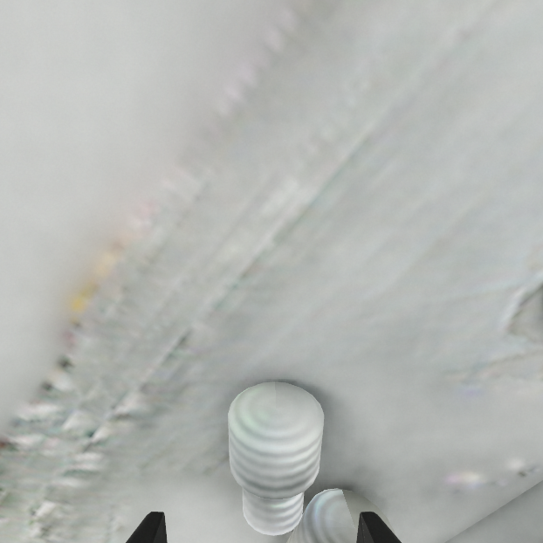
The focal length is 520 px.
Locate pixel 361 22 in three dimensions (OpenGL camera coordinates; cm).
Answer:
(1.6, 4.5, -9.7)

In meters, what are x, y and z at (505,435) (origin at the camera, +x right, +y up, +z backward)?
(0.067, -0.047, -0.151)

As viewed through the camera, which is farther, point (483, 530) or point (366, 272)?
point (483, 530)

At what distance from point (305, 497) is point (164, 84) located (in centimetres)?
12.8

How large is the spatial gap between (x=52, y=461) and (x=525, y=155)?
5.92 inches

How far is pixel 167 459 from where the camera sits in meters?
0.155

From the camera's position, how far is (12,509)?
166 millimetres

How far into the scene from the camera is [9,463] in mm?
155

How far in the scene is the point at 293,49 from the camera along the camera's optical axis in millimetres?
99

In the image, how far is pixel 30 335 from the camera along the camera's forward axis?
0.430ft

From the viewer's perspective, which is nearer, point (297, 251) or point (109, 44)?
point (109, 44)

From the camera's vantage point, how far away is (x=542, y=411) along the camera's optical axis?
0.146m

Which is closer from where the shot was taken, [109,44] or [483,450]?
[109,44]

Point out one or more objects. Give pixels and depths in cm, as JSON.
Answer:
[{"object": "small white bottle", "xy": [258, 457], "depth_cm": 12.1}]

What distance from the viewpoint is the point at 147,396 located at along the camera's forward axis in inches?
5.59

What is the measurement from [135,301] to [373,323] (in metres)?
0.059

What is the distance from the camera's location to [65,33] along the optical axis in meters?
0.097

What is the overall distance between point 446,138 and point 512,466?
0.346 ft
